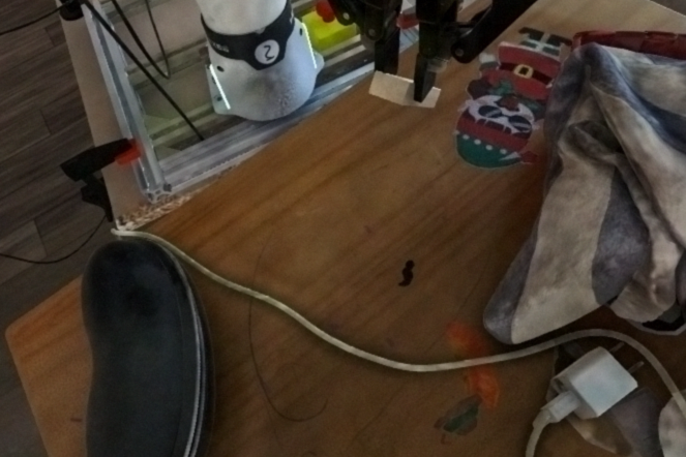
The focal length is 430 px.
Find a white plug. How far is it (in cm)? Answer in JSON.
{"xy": [560, 401], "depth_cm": 23.4}
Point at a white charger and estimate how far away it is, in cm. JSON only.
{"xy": [593, 387], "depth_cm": 23.1}
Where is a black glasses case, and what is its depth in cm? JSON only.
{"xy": [162, 387], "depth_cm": 22.3}
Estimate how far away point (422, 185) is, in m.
0.335
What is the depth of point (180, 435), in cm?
22.4
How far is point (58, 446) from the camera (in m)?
0.278
